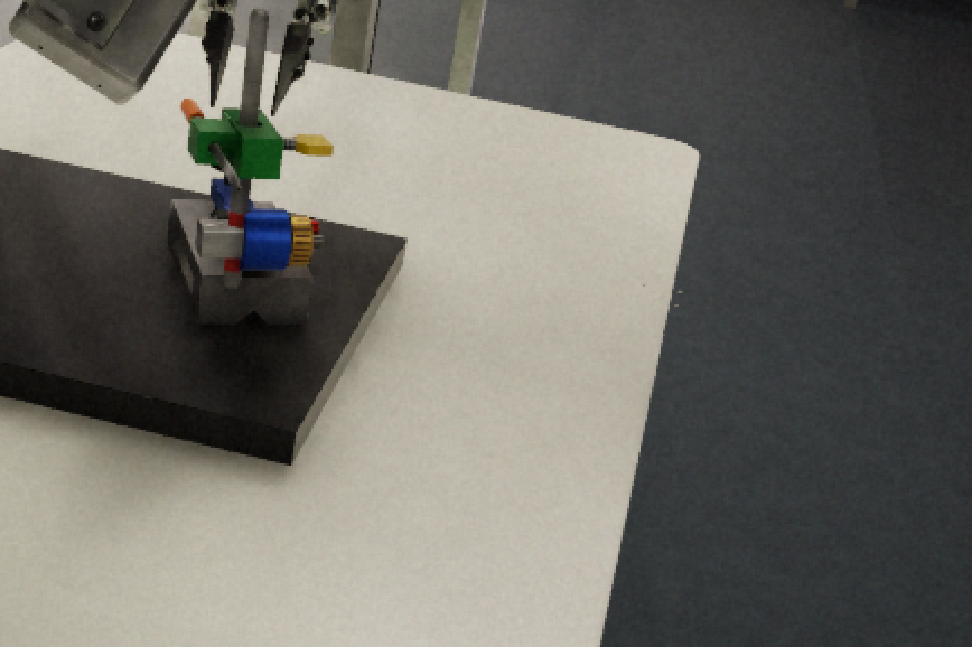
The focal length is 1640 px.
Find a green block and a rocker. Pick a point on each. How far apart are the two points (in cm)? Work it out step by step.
Green block: at (258, 160), depth ≈ 84.9 cm
Rocker: at (274, 236), depth ≈ 88.0 cm
Difference across the image ≈ 3.9 cm
Depth difference = 88.0 − 84.9 = 3.1 cm
Distance = √(difference across the image² + depth difference²) = √(3.9² + 3.1²) = 5.0 cm
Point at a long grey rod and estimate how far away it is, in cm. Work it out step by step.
Pixel: (258, 43)
Edge pixels: (247, 127), (260, 9)
Size in the image = √((260 − 247)² + (127 − 9)²) = 119 px
True size ≈ 6.3 cm
Distance from the camera = focal length × true size ÷ size in the image = 1640 × 6.3 ÷ 119 = 86.8 cm
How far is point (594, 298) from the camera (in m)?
1.09
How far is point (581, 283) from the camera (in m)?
1.11
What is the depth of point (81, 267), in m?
0.96
